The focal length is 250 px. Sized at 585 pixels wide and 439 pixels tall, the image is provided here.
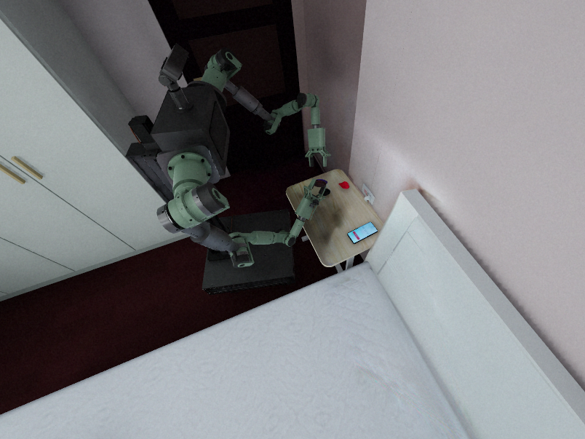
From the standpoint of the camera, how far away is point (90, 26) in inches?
58.82

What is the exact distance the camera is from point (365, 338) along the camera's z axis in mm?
1214

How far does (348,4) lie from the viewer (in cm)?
113.1

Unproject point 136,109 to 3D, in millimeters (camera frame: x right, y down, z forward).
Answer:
(-1103, -811, 1920)

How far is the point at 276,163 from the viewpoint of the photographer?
271.9 cm

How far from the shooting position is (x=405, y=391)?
1.086 metres

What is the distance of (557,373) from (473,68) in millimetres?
829

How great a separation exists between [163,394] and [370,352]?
0.934 m

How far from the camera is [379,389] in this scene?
3.629ft

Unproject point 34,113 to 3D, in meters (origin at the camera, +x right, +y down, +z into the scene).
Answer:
(-1.152, -0.492, 1.264)

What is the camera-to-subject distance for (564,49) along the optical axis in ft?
1.305

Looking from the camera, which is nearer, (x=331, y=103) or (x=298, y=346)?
(x=298, y=346)

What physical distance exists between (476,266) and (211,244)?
2.908 ft

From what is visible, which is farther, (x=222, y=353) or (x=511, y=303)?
(x=222, y=353)

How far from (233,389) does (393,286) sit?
0.854 meters

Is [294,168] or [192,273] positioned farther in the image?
[294,168]

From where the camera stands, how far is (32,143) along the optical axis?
1365mm

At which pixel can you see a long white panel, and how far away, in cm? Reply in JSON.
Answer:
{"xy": [514, 428], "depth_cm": 75.0}
